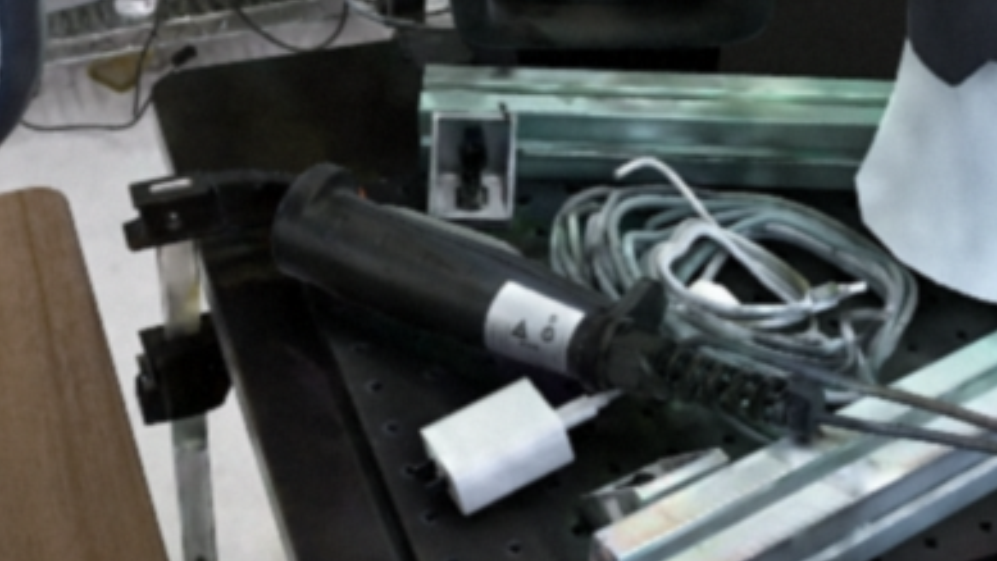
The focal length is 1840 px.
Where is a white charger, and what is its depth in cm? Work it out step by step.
Position in the image: (477, 464)
Edge pixels: (438, 474), (609, 389)
Apparent span = sqrt((609 - 438)**2 + (474 - 389)**2) = 191 px
Physical span ~ 7.6 cm
Distance = focal length * physical span / apparent span = 1840 * 7.6 / 191 = 73.2 cm
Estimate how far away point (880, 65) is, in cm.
101.9
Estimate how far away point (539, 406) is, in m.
0.712
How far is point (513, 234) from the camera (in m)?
0.856
